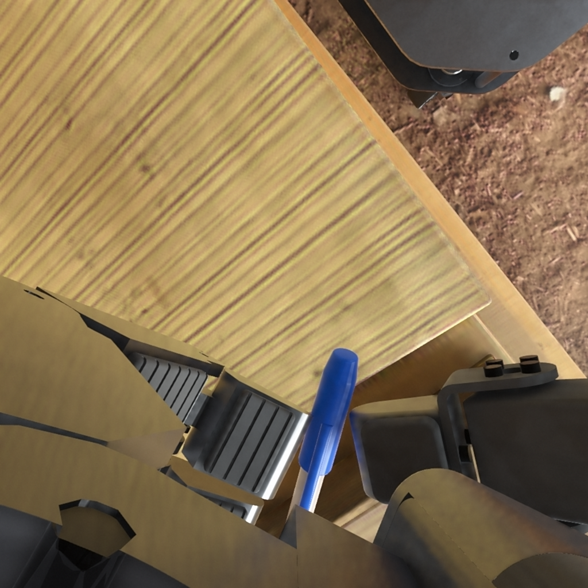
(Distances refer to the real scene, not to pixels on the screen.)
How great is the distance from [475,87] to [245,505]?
0.855 m

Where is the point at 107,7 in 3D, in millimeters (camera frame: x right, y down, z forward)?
(-57, -88, 125)

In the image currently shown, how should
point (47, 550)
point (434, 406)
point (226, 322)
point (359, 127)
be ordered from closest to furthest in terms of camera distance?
point (47, 550) → point (434, 406) → point (359, 127) → point (226, 322)

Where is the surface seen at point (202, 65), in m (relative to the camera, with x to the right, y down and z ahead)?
(-0.028, -0.070, 0.125)

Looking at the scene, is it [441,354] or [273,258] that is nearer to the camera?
[273,258]

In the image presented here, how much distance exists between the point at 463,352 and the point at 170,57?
0.522 feet

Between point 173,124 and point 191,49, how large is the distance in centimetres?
2.3

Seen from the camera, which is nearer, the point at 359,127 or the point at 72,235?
the point at 359,127

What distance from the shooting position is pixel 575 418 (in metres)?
0.076

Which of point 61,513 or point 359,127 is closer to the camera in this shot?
point 61,513

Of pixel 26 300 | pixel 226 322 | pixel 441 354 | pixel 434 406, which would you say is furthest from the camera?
pixel 441 354

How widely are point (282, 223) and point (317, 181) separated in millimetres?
18

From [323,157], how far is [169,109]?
52 millimetres

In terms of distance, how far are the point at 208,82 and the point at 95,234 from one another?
66mm

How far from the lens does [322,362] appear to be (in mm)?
145

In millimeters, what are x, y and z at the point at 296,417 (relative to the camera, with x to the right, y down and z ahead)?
(1, 31, 102)

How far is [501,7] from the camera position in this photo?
0.569m

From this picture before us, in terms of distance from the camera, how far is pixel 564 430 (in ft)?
0.252

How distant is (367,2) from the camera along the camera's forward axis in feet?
1.958

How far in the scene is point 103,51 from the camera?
0.129 m

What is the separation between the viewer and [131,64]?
128 mm

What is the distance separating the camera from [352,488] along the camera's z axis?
0.175m

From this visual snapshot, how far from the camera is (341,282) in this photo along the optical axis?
0.136 metres
